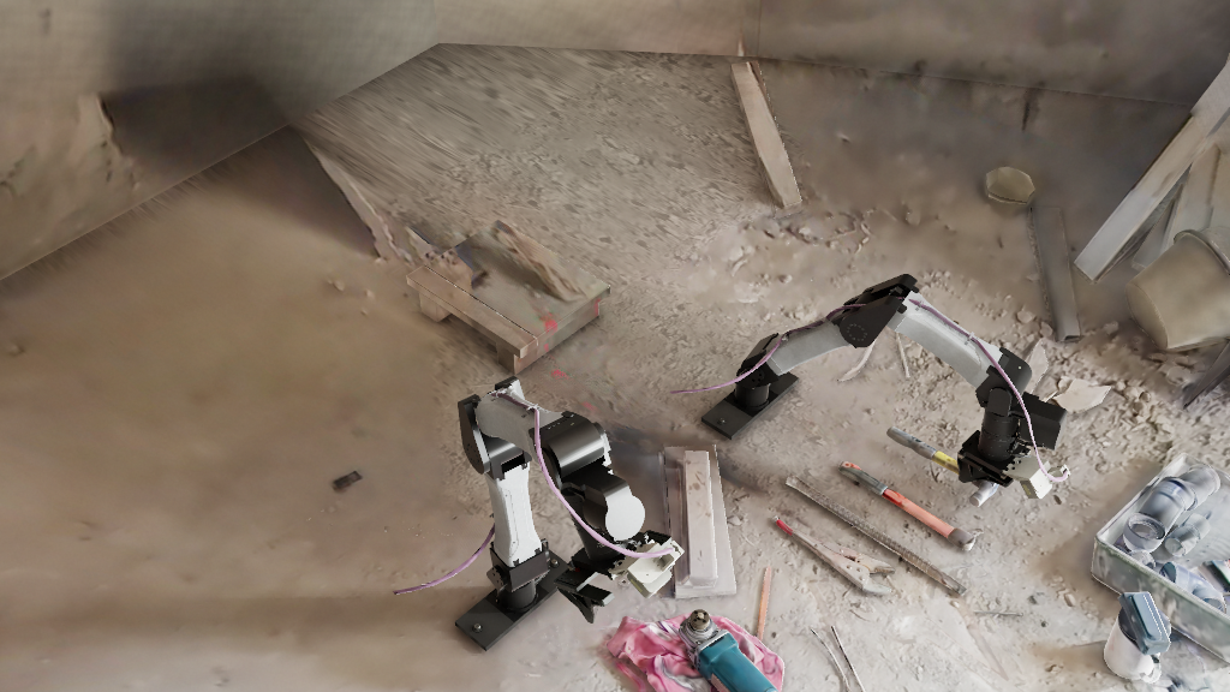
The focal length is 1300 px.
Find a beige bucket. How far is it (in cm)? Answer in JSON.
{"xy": [1201, 308], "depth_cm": 247.4}
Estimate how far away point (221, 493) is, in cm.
233.3
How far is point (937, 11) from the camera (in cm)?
321.7
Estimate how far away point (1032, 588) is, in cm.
216.3
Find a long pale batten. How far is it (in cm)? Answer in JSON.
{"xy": [1127, 214], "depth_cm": 267.4}
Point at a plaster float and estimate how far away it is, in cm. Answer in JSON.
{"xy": [705, 532], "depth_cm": 218.9}
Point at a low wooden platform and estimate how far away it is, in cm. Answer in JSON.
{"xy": [543, 312], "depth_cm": 254.7}
